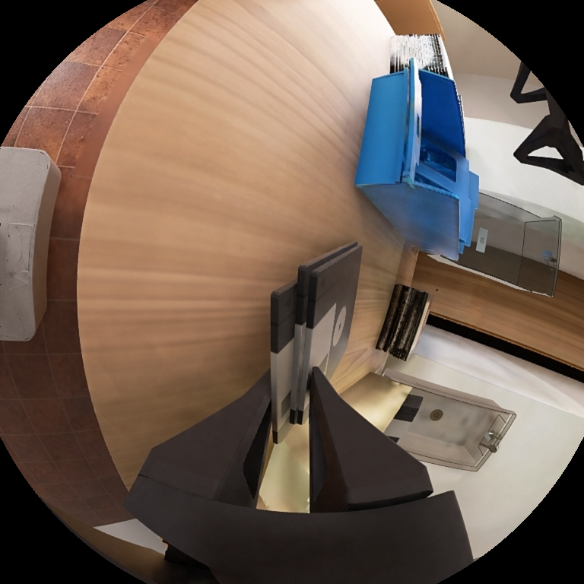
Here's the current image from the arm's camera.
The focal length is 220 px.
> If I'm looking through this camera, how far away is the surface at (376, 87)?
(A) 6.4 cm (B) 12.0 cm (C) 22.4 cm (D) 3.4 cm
(B)
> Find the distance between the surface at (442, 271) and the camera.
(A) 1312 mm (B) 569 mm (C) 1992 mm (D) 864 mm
(B)
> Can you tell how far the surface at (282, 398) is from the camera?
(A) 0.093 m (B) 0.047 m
(A)
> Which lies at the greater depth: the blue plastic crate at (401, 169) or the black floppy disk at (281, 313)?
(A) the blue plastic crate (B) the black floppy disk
(A)
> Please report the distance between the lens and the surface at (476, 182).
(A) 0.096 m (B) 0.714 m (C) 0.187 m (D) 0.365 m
(C)
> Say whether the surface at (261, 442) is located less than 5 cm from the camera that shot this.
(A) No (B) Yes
(A)
